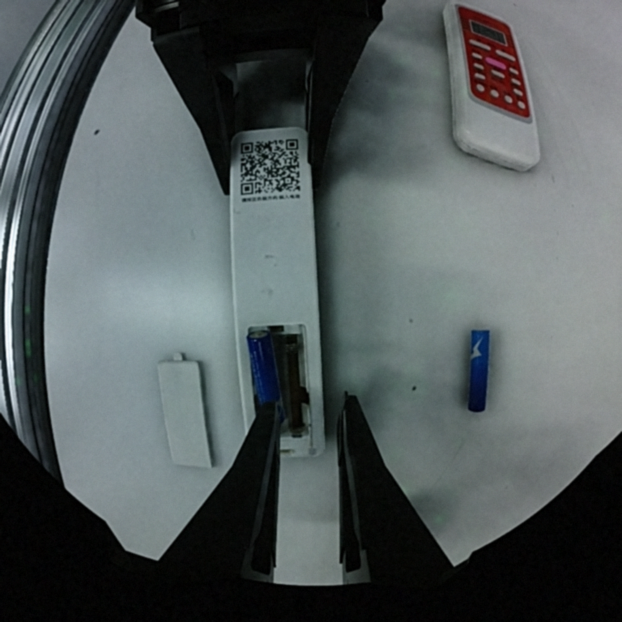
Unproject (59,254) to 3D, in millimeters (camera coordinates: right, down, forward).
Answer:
(-159, -36, 149)

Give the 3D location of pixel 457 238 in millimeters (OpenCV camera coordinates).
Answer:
(76, -38, 146)

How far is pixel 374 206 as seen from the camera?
14.6 centimetres

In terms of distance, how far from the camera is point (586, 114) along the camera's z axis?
0.140m

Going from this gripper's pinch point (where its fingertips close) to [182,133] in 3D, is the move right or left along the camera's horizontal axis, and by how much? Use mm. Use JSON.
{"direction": "left", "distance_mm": 71}

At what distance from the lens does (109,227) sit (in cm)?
14.8

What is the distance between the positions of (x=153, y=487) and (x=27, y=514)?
0.624ft

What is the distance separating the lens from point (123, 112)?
0.145 metres

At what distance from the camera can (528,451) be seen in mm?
150

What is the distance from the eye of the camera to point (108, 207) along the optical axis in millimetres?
147

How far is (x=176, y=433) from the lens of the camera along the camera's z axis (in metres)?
0.148

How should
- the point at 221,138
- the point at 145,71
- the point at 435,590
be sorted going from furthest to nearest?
the point at 145,71 → the point at 221,138 → the point at 435,590

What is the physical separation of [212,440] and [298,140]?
0.155m

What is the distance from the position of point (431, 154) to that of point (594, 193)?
13.6cm

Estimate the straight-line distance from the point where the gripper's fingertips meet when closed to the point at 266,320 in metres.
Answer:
0.041

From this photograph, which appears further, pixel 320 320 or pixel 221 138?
pixel 320 320

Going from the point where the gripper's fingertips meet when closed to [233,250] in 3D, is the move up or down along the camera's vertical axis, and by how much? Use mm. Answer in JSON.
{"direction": "up", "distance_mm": 62}

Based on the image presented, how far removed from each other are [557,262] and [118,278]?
0.257 m

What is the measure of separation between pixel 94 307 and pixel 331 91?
0.541 feet

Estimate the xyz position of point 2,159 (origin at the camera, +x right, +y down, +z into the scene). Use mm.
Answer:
(-239, -118, 133)

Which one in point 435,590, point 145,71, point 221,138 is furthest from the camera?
point 145,71

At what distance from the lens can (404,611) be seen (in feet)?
0.044

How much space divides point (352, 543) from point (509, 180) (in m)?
0.195

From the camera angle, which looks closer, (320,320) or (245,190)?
(245,190)

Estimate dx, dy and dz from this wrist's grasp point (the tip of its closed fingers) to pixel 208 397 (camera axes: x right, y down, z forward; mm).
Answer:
(-52, 7, 42)

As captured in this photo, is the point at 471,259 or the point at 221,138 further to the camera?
the point at 471,259

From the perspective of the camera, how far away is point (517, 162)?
5.21 inches
